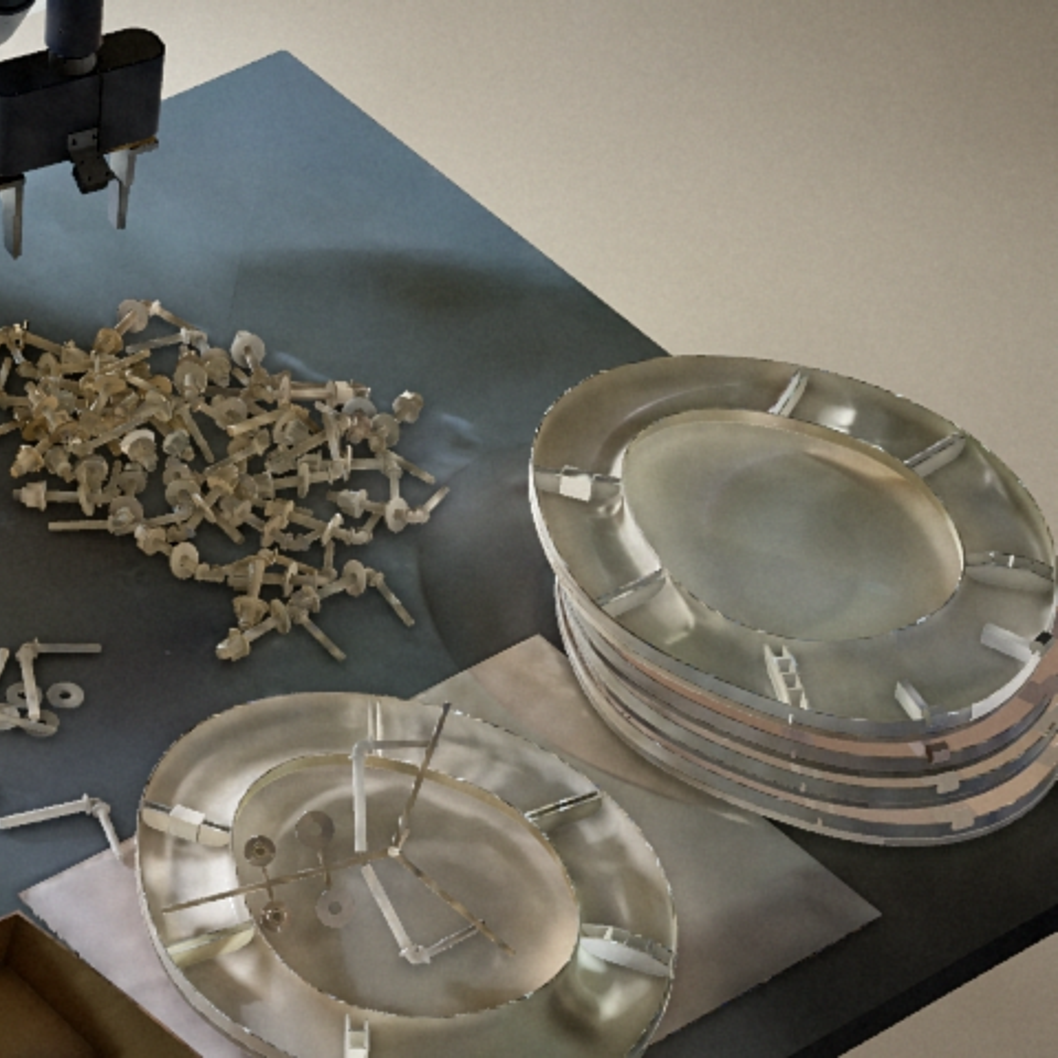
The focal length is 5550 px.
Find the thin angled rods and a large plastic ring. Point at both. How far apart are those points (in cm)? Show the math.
Thin angled rods: at (463, 911), depth ≈ 413.2 cm
Large plastic ring: at (713, 583), depth ≈ 434.6 cm
Difference across the image ≈ 31.4 cm
Depth difference = 434.6 - 413.2 = 21.4 cm
Straight-line distance = √(difference across the image² + depth difference²) = √(31.4² + 21.4²) = 38.0 cm
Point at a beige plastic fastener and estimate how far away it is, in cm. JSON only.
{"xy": [406, 413], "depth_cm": 461.3}
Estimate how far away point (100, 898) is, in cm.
418.1
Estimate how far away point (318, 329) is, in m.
4.712
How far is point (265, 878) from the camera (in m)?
4.129
